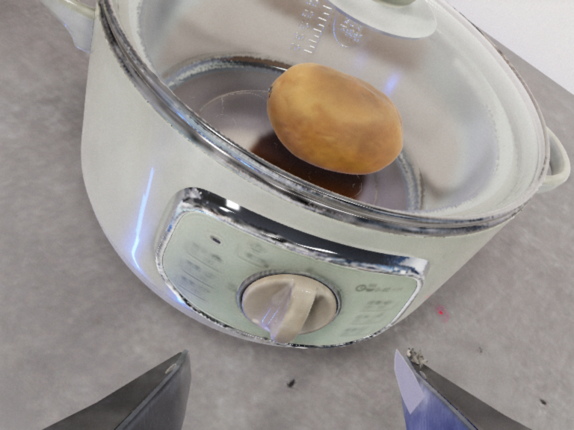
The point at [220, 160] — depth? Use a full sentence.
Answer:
In camera coordinates, the point at [220, 160] has a depth of 15.5 cm.
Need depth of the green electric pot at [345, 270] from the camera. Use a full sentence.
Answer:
Measured from the camera, the green electric pot at [345, 270] is 17.3 cm away.
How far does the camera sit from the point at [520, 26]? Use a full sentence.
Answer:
The distance between the lens and the point at [520, 26] is 66.6 cm.
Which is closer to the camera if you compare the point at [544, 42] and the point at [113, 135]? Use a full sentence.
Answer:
Of the point at [113, 135] and the point at [544, 42], the one nearer the lens is the point at [113, 135].
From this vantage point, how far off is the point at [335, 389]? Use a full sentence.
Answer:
The distance between the lens and the point at [335, 389] is 26.3 cm.
